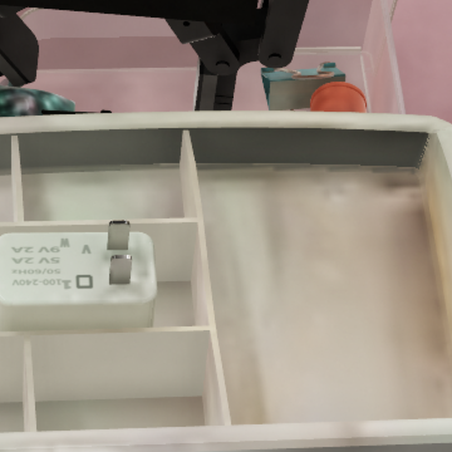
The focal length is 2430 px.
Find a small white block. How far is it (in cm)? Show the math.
Position in the image: (52, 269)
Edges: (72, 232), (75, 330)
Span in the image = sqrt((75 - 72)^2 + (330 - 232)^2) = 98 px
Real span ≈ 3.0 cm
Distance = focal length * real span / span in the image = 2430 * 3.0 / 98 = 74.4 cm
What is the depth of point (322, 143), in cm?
82.5
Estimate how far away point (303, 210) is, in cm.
82.2
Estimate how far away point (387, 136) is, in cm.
82.3
